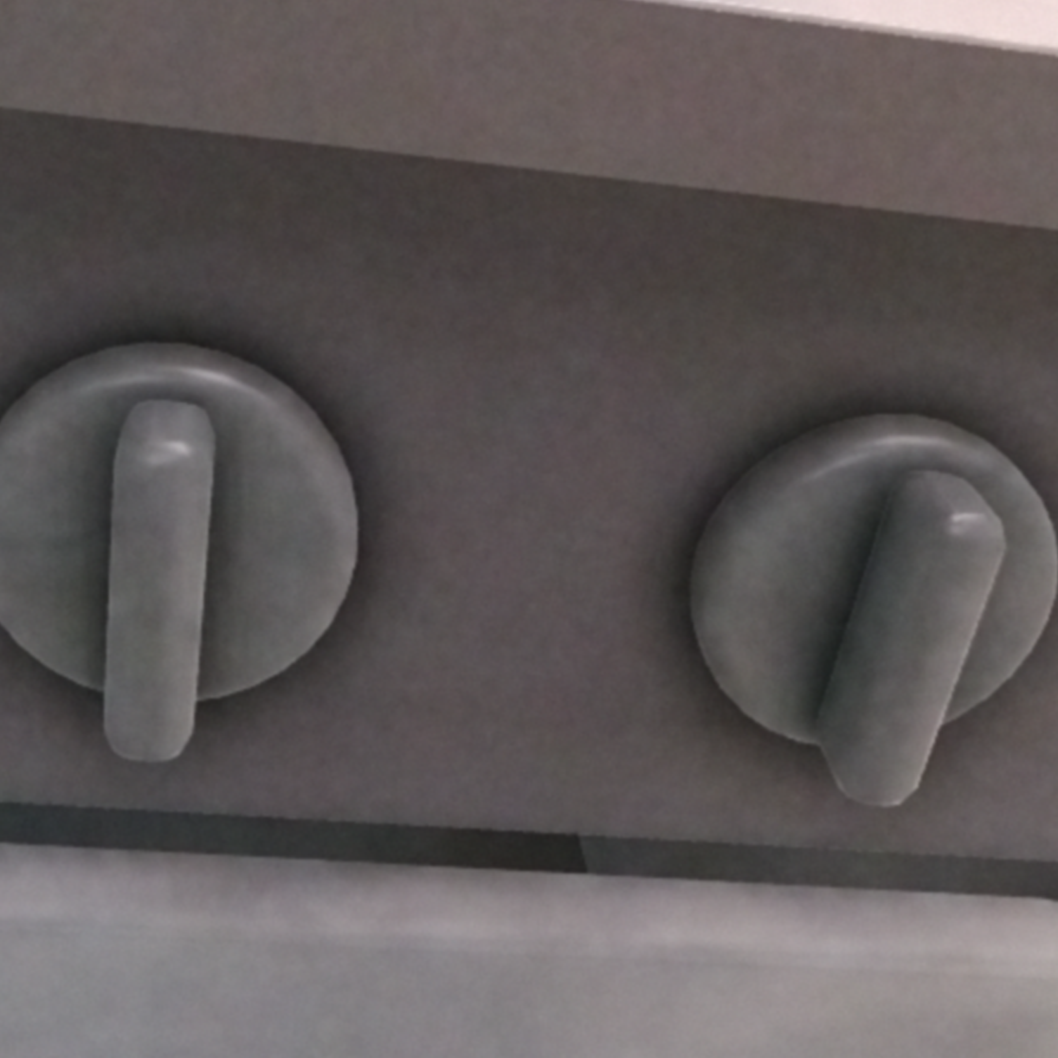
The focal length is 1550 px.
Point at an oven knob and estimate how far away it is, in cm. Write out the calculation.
Position in the image: (846, 547)
Edges: (755, 720), (987, 442)
Apparent size = sqrt((987 - 755)**2 + (720 - 442)**2) = 362 px
Real size ~ 3.6 cm
Distance from the camera = focal length * real size / apparent size = 1550 * 3.6 / 362 = 15.4 cm
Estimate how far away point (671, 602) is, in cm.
16.3
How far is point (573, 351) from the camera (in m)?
0.147
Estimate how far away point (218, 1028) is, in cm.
17.1
